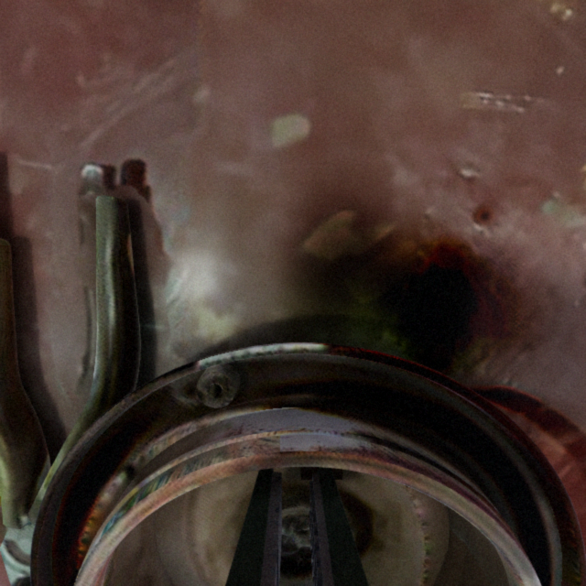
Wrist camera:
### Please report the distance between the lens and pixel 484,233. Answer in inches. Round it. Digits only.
4

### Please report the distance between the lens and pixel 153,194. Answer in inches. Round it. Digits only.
4

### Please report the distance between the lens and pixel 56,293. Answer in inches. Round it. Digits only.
4

